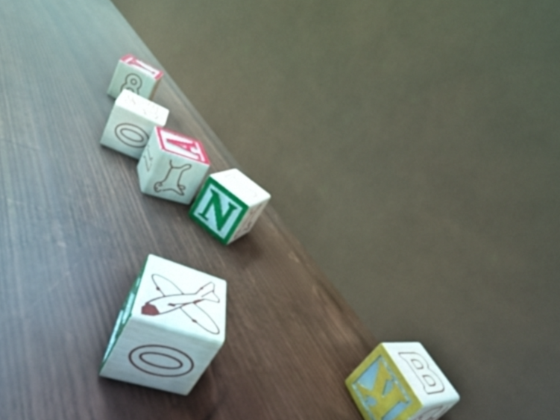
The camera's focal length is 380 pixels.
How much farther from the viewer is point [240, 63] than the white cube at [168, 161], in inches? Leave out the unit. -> 5.3
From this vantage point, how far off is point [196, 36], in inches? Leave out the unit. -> 16.0
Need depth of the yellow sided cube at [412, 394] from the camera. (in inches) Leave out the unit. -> 5.9
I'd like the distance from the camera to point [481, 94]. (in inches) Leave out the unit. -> 7.7
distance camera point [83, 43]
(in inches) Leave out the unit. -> 14.7
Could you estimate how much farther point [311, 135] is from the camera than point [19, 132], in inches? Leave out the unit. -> 2.8
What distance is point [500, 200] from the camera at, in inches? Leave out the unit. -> 7.2
